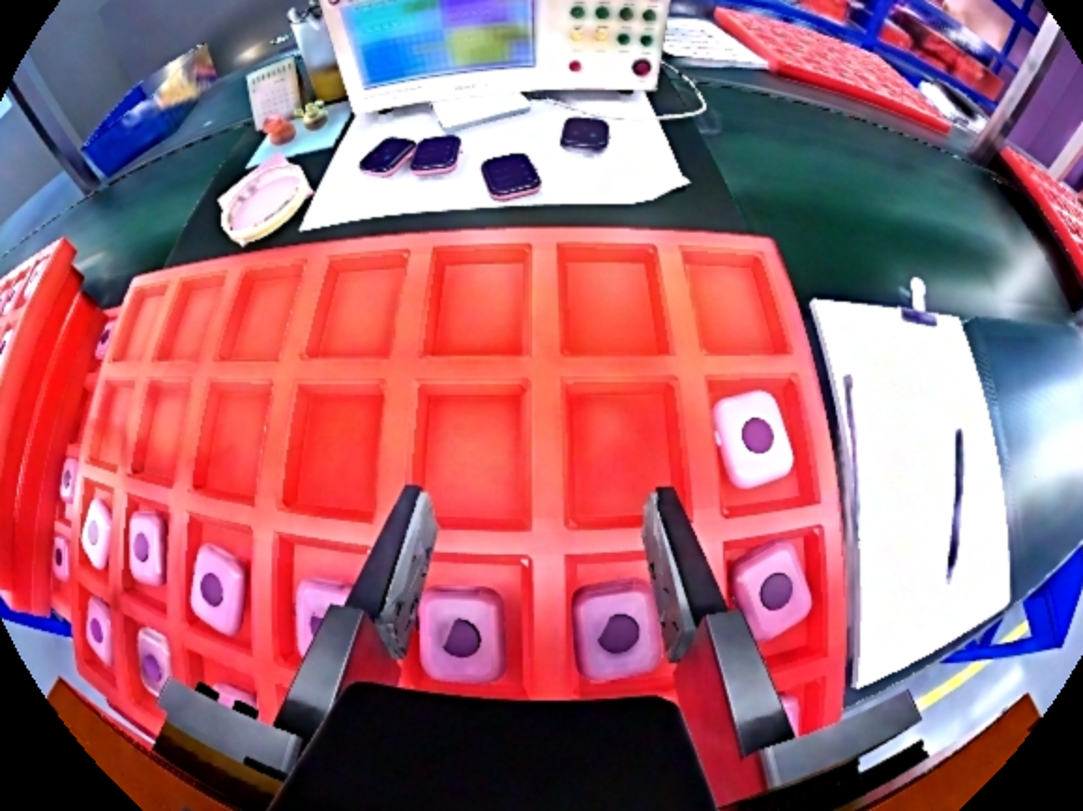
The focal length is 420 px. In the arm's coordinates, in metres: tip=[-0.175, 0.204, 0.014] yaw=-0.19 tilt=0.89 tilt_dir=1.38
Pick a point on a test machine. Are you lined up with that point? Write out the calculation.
Test machine: pixel (467, 17)
Where the gripper would land, going straight down: (544, 531)
Error right in the picture ≈ -0.063 m
Error up in the picture ≈ 0.346 m
Picture right, in the arm's axes = (cos(yaw), sin(yaw)) = (cos(-0.19), sin(-0.19)) = (0.982, -0.189)
Picture up, in the arm's axes = (-sin(yaw), cos(yaw)) = (0.189, 0.982)
Move = error right × picture right + error up × picture up = -0.063 × (0.982, -0.189) + 0.346 × (0.189, 0.982) = (0.004, 0.352) m
Goal = tip + move = (-0.175, 0.204) + (0.004, 0.352) = (-0.171, 0.556) m
Distance to move = √(0.004² + 0.352²) = 0.352 m
Lined up (within 0.02 m)? 0.352 ≥ 0.02, so no
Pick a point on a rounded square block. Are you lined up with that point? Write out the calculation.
Rounded square block: pixel (454, 637)
Where the gripper would land, going straight down: (544, 531)
Error right in the picture ≈ -0.037 m
Error up in the picture ≈ -0.049 m
Picture right, in the arm's axes = (cos(yaw), sin(yaw)) = (cos(-0.19), sin(-0.19)) = (0.982, -0.189)
Picture up, in the arm's axes = (-sin(yaw), cos(yaw)) = (0.189, 0.982)
Move = error right × picture right + error up × picture up = -0.037 × (0.982, -0.189) + (-0.049) × (0.189, 0.982) = (-0.046, -0.041) m
Goal = tip + move = (-0.175, 0.204) + (-0.046, -0.041) = (-0.221, 0.163) m
Distance to move = √((-0.046)² + (-0.041)²) = 0.062 m
Lined up (within 0.02 m)? 0.062 ≥ 0.02, so no
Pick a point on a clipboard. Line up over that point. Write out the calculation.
Clipboard: pixel (904, 454)
Where the gripper would land, going straight down: (544, 531)
Error right in the picture ≈ 0.272 m
Error up in the picture ≈ 0.030 m
Picture right, in the arm's axes = (cos(yaw), sin(yaw)) = (cos(-0.19), sin(-0.19)) = (0.982, -0.189)
Picture up, in the arm's axes = (-sin(yaw), cos(yaw)) = (0.189, 0.982)
Move = error right × picture right + error up × picture up = 0.272 × (0.982, -0.189) + 0.030 × (0.189, 0.982) = (0.273, -0.022) m
Goal = tip + move = (-0.175, 0.204) + (0.273, -0.022) = (0.098, 0.182) m
Distance to move = √(0.273² + (-0.022)²) = 0.274 m
Already lined up (within 0.02 m)? 0.274 ≥ 0.02, so no
